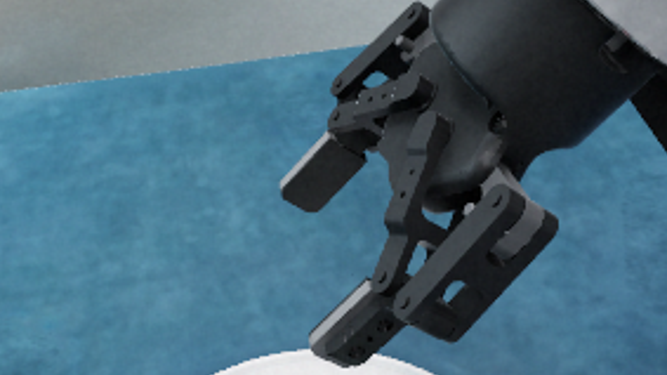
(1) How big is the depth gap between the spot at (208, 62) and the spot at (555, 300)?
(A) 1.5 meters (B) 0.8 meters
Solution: A
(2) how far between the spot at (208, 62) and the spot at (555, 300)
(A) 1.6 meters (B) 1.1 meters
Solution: A
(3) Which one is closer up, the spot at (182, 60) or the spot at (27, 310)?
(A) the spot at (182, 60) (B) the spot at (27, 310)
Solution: B
